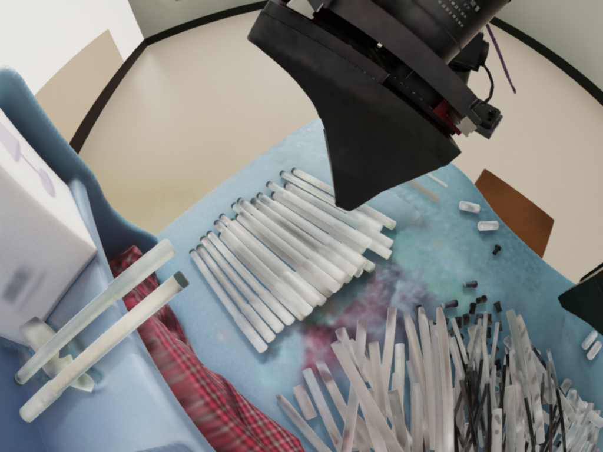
- the pen refill at pixel x=488, y=445 or the finished pen at pixel x=86, y=314 nearer to camera
A) the pen refill
B) the finished pen
- B
- What's the distance from my viewpoint to the pen barrel at pixel x=428, y=364?
A) 3.7 centimeters
B) 19.0 centimeters
C) 6.3 centimeters
D) 11.0 centimeters
- B
- Can you tell how far the spot at pixel x=355, y=265 is from the camera?
A) 25.7 centimeters
B) 88.8 centimeters
C) 47.7 centimeters
- A
- Give me the range from the camera to the spot at pixel x=411, y=320.
A) 31.4 centimeters
B) 21.9 centimeters
- B
